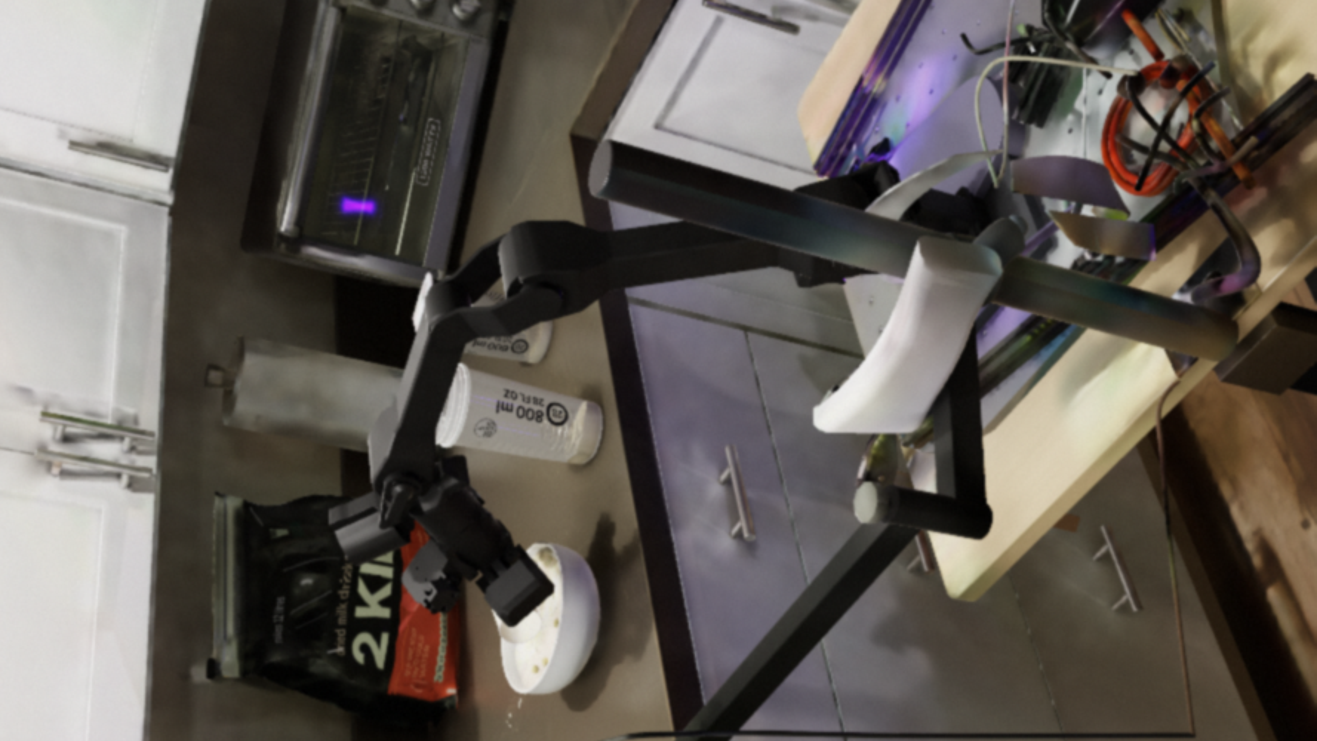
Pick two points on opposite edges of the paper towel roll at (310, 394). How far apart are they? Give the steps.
Real span ≈ 12.7 cm
Edge pixels: (301, 440), (319, 351)
Span in pixels = sqrt((319 - 301)^2 + (440 - 351)^2) = 91 px
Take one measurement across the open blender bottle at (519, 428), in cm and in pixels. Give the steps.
Real span ≈ 7.8 cm
Edge pixels: (512, 454), (532, 386)
Span in pixels = sqrt((532 - 512)^2 + (454 - 386)^2) = 71 px
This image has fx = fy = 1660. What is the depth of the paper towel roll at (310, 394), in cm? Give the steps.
Depth = focal length * real span / span in pixels = 1660 * 12.7 / 91 = 231.7 cm
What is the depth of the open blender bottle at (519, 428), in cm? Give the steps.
Depth = focal length * real span / span in pixels = 1660 * 7.8 / 71 = 182.4 cm
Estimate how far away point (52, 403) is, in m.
1.923
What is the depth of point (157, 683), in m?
2.140
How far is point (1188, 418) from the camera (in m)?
2.326
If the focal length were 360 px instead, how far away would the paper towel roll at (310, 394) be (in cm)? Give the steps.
Depth = focal length * real span / span in pixels = 360 * 12.7 / 91 = 50.2 cm
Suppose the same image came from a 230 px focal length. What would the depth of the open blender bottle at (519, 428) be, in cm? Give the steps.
Depth = focal length * real span / span in pixels = 230 * 7.8 / 71 = 25.3 cm
